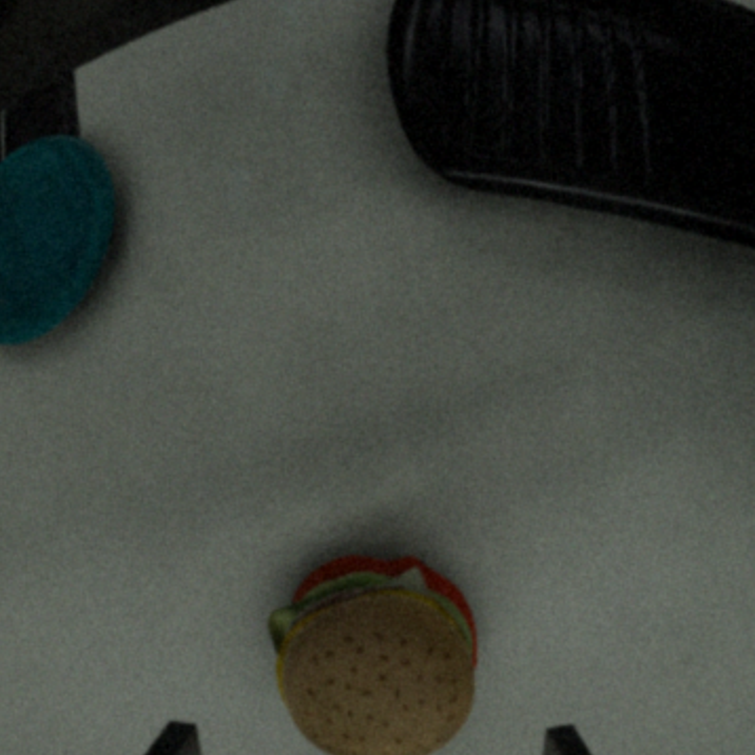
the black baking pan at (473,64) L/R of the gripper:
right
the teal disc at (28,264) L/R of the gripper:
left
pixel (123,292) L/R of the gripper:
left
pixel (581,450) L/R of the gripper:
right
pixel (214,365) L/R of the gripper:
left
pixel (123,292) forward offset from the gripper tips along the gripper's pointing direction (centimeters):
8.9
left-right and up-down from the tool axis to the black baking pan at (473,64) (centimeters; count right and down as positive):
(4.7, -25.0)
